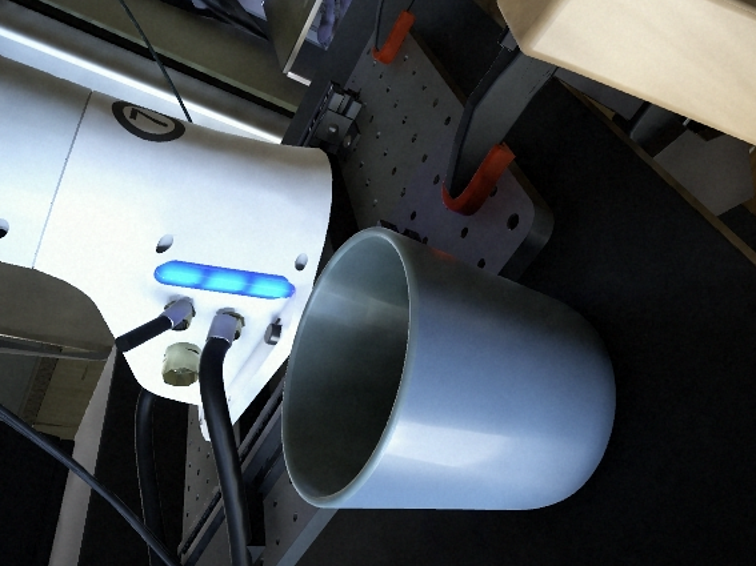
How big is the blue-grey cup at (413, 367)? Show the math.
True span ≈ 11.8 cm
Endpoints: (286, 366), (613, 369)
Span in the image = sqrt((613 - 286)^2 + (369 - 366)^2) = 327 px
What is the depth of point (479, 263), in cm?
28.0
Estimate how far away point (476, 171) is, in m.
0.287
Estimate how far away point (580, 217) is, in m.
0.248
